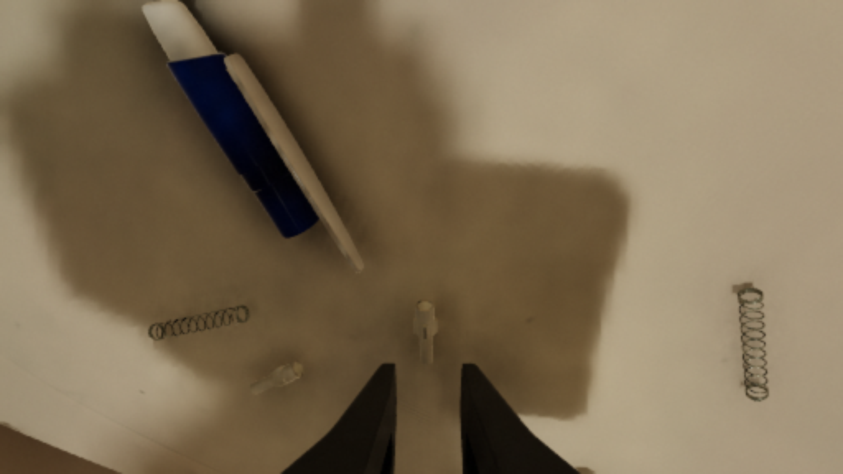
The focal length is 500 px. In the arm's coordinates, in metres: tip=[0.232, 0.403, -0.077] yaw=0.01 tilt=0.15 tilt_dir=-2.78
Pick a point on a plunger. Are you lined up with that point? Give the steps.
Plunger: pixel (293, 371)
Going straight down, the gripper lands at: (435, 346)
Gap right in the picture ≈ -0.036 m
Gap up in the picture ≈ -0.009 m
Picture right, in the arm's axes = (cos(yaw), sin(yaw)) = (cos(0.01), sin(0.01)) = (1.000, 0.010)
Picture up, in the arm's axes = (-sin(yaw), cos(yaw)) = (-0.010, 1.000)
Move = gap right × picture right + gap up × picture up = -0.036 × (1.000, 0.010) + (-0.009) × (-0.010, 1.000) = (-0.036, -0.009) m
Target = tip + move = (0.232, 0.403) + (-0.036, -0.009) = (0.196, 0.394) m
Length of the move = √((-0.036)² + (-0.009)²) = 0.037 m
Lined up (within 0.02 m)? 0.037 ≥ 0.02, so no
